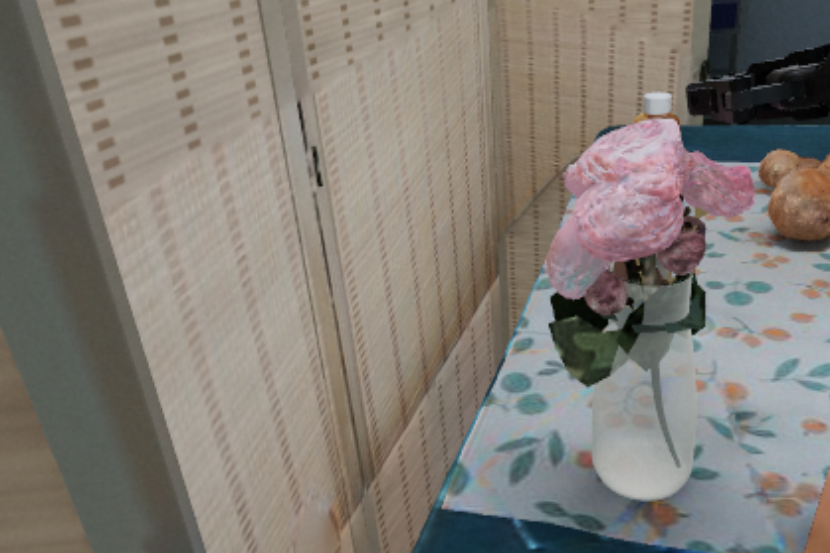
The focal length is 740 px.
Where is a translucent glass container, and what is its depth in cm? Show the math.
Position in the image: (634, 442)
Edges: (592, 415), (697, 415)
Apparent span = 697 - 592 = 105 px
Real span ≈ 7.9 cm
Distance from the camera = focal length × real span / apparent span = 740 × 7.9 / 105 = 55.7 cm
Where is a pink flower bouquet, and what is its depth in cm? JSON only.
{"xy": [648, 203], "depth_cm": 46.6}
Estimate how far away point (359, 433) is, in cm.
94.5
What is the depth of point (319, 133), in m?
0.795
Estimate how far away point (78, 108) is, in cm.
51.2
